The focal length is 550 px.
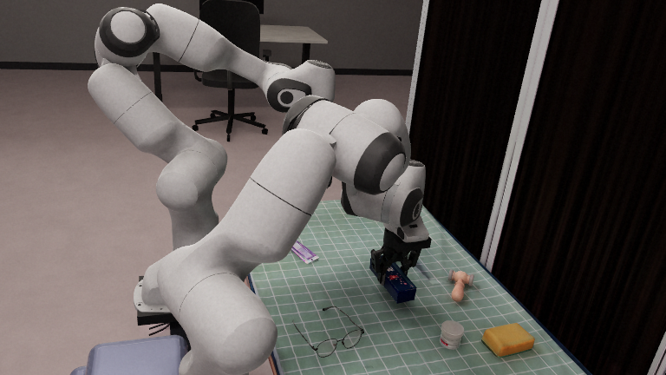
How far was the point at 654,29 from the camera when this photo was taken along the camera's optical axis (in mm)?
1196

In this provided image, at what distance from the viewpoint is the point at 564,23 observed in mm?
1348

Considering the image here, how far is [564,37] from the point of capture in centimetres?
135.2

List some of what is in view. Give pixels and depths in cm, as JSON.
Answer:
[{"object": "wire rimmed eyeglasses", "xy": [323, 350], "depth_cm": 123.4}, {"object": "t-shaped toy", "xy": [454, 276], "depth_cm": 155.9}, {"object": "yellow sponge", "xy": [499, 342], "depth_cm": 129.4}, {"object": "blue box", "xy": [399, 293], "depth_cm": 136.3}]

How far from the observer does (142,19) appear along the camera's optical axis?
1.145 meters

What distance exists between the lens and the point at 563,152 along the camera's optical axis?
1416 mm

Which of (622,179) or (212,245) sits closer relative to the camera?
(212,245)

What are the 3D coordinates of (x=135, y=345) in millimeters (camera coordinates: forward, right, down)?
(1191, -430, 343)

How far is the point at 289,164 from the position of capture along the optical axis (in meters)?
0.779

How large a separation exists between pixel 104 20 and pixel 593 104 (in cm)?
113.1

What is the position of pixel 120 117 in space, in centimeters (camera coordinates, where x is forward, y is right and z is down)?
(116.7, -45.3, -14.9)

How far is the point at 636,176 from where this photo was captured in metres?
1.288

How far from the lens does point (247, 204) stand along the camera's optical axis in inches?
30.90

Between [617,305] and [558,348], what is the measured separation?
0.650ft

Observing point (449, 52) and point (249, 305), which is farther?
point (449, 52)

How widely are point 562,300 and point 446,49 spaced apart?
3.186ft

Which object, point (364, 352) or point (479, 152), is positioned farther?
point (479, 152)

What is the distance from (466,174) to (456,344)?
93.6 centimetres
